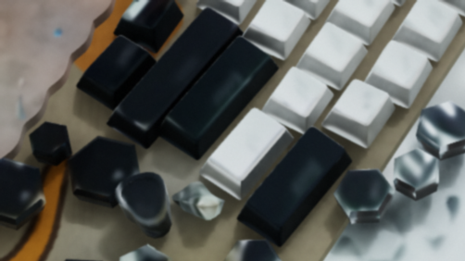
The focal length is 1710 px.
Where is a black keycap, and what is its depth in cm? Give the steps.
Position in the image: (294, 183)
Edge pixels: (256, 232), (333, 140)
Apparent size = √((333 − 256)² + (232 − 140)²) = 120 px
Physical size ≈ 3.5 cm
Depth = focal length × physical size ÷ apparent size = 1710 × 3.5 ÷ 120 = 49.9 cm
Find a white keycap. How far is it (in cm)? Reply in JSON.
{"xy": [398, 68], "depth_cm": 50.9}
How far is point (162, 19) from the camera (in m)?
0.525
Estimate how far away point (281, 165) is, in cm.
49.4
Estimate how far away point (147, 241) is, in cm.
50.0
